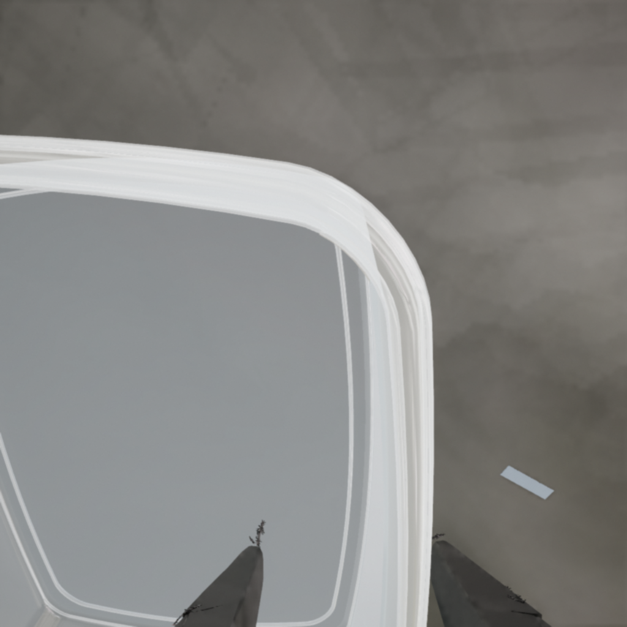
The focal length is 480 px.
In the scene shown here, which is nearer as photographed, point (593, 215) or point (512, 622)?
point (512, 622)

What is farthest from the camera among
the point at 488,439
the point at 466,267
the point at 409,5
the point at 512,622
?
the point at 488,439

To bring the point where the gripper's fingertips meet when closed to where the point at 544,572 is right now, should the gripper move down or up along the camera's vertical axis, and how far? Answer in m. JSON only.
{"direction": "down", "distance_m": 0.033}

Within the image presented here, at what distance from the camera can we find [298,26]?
0.385 ft

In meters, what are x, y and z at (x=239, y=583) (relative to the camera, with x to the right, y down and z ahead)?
(-0.016, 0.059, 0.105)

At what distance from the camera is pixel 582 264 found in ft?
0.436

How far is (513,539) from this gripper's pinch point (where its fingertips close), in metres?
0.083

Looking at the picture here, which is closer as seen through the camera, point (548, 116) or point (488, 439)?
point (548, 116)

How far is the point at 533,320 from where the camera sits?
0.140 m

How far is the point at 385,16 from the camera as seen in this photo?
115 millimetres

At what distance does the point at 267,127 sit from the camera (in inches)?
5.00

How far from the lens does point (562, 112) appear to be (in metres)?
0.119

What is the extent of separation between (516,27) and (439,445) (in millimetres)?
120

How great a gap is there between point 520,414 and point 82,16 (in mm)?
165

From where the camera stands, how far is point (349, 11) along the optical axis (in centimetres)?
11.5

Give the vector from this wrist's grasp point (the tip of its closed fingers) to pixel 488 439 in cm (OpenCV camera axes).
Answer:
(4.8, -2.0, 3.7)

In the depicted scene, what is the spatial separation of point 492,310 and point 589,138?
50 mm

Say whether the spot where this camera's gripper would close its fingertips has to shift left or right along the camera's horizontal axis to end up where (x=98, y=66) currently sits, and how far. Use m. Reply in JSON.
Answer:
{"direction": "left", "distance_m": 0.064}

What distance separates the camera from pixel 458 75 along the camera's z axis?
11.8 cm

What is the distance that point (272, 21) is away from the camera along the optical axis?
118mm

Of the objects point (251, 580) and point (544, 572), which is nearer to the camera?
point (251, 580)

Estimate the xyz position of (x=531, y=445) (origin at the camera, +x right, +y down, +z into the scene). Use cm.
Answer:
(7.0, 4.3, 15.6)

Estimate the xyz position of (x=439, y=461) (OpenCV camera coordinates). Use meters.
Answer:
(0.042, 0.049, 0.162)

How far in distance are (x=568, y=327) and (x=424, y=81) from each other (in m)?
0.080

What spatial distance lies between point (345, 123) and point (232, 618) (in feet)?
0.377

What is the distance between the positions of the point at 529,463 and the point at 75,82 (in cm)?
17.6

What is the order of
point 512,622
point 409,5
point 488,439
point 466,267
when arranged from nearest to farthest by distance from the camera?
point 512,622 < point 409,5 < point 466,267 < point 488,439
